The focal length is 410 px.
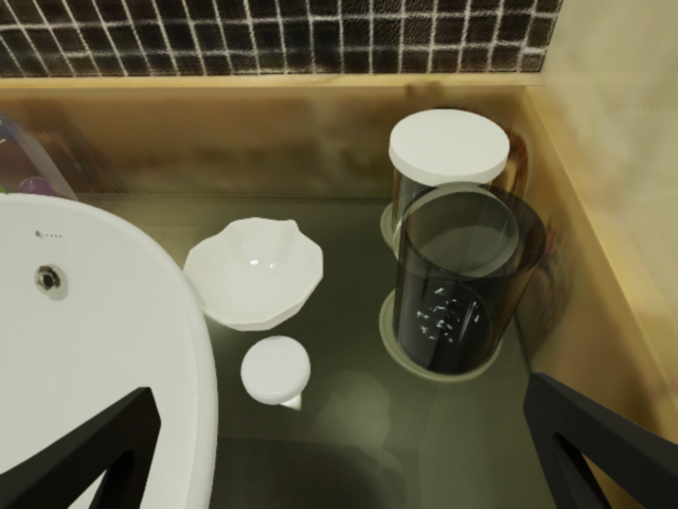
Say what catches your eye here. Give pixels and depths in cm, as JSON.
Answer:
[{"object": "white scalloped dish", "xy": [277, 257], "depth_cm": 32.0}, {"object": "coaster", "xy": [397, 353], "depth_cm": 27.3}, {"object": "dark glass tumbler", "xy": [468, 225], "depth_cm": 25.5}]

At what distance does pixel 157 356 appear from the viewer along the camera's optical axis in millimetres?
290

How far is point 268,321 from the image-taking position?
10.09 inches

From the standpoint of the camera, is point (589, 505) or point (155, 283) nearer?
point (589, 505)

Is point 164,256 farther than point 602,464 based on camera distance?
Yes

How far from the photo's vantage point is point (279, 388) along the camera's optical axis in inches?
9.89

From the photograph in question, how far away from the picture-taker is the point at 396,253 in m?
0.299

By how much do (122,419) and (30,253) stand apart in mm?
325

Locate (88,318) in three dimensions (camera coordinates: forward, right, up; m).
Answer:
(0.337, -0.205, -0.052)

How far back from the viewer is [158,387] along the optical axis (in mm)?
284

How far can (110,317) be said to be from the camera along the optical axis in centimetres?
32.7

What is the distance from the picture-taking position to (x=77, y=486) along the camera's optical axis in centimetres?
7.8

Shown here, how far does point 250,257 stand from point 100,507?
23.6 cm

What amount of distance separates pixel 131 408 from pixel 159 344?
0.679 feet

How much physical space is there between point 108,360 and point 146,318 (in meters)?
0.061

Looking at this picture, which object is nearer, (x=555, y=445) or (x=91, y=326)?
(x=555, y=445)

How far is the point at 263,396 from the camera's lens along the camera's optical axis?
25.0 centimetres

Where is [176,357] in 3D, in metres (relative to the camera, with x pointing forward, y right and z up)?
(0.266, -0.105, -0.067)
